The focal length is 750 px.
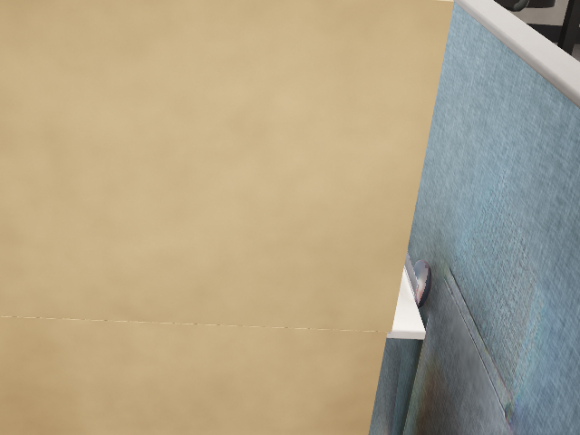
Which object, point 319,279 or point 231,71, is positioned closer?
point 231,71

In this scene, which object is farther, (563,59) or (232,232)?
(563,59)

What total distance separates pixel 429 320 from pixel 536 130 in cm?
37.0

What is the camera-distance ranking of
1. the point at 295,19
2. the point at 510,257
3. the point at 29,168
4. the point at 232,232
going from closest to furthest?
the point at 295,19
the point at 29,168
the point at 232,232
the point at 510,257

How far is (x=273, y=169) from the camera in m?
0.61

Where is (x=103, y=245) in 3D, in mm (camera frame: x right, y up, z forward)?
(-158, -23, 635)

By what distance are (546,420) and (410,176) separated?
0.763 feet

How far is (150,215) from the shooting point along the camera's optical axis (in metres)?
0.62

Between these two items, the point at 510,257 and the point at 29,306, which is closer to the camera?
the point at 29,306

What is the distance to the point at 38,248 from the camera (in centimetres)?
63.3

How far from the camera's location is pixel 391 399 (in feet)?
3.79

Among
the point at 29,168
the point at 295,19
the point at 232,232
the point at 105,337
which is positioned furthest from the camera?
the point at 105,337

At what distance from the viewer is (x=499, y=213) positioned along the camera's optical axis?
757mm

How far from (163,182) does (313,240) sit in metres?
0.14

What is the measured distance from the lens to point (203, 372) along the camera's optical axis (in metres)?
0.70

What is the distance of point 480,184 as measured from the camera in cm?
81.6

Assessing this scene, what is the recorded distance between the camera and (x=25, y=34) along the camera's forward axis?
0.55 m

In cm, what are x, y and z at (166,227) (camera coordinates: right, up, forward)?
(-10.4, -0.9, 63.1)

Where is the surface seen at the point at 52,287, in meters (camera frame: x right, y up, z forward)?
(-0.207, -0.061, 0.652)

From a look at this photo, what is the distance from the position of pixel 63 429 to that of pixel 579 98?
55.4 centimetres

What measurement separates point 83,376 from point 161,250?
6.20 inches

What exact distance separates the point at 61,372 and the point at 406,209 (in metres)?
0.35

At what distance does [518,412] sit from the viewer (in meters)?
0.69
